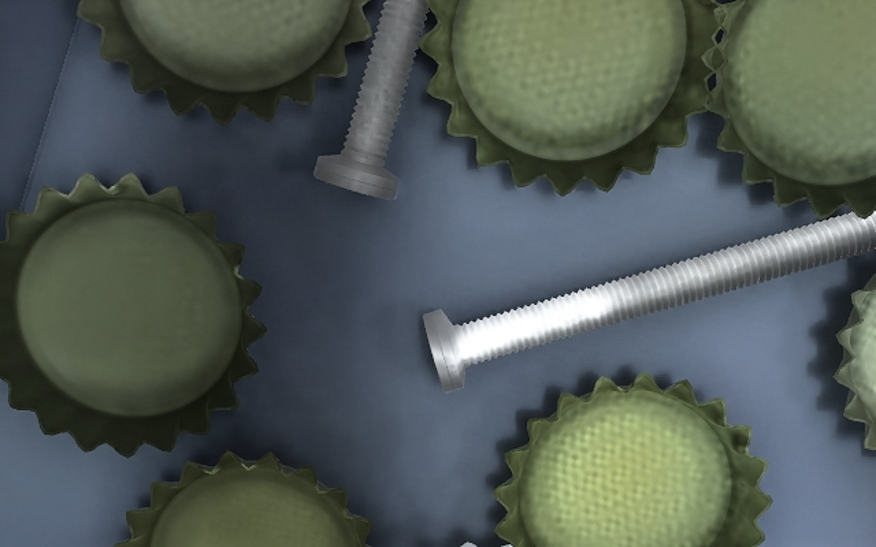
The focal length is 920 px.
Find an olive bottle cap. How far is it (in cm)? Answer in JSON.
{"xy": [99, 302], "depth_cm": 10.6}
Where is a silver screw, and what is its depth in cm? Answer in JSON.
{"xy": [804, 245], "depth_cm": 10.2}
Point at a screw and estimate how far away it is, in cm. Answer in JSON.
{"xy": [389, 62], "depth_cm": 9.6}
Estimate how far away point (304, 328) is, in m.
0.11
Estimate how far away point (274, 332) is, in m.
0.11
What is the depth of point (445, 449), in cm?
11.2
